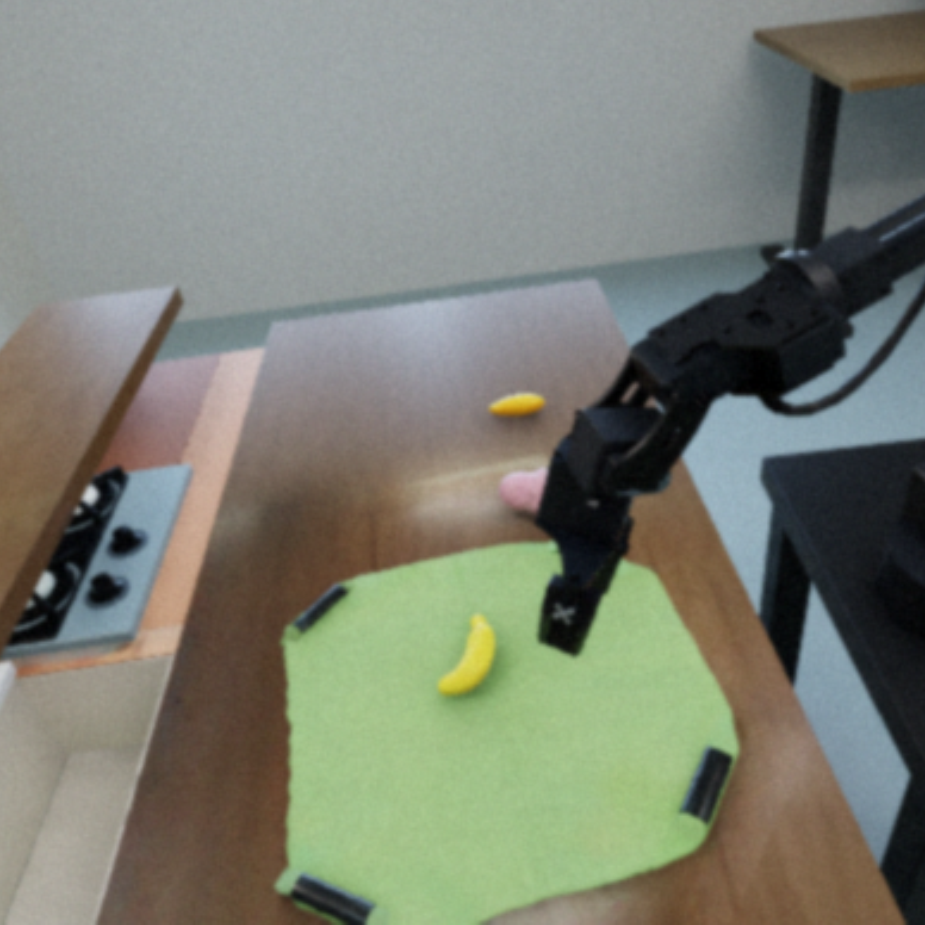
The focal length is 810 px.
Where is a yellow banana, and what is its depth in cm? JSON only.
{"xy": [456, 680], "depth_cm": 57.6}
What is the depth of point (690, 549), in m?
0.686
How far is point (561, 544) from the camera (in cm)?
43.8
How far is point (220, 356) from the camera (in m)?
1.116
